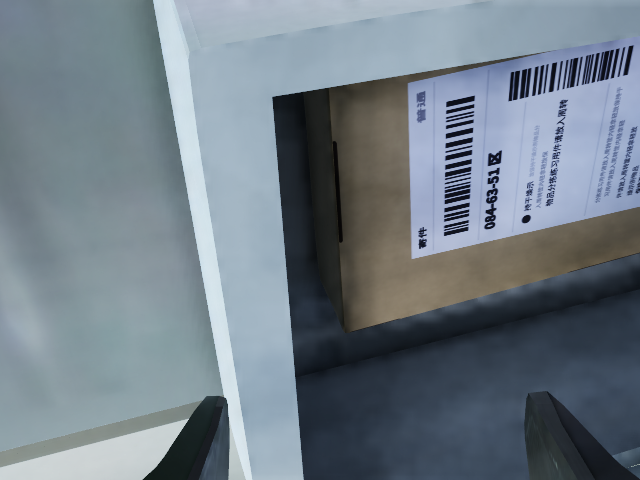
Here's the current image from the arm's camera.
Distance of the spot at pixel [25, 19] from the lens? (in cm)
21.2 cm

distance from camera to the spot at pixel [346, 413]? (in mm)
318 mm

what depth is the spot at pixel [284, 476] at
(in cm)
22.8 cm

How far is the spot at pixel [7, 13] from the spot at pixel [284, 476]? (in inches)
6.3 in

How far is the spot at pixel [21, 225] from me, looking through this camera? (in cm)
25.1 cm

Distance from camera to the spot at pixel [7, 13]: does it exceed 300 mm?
no

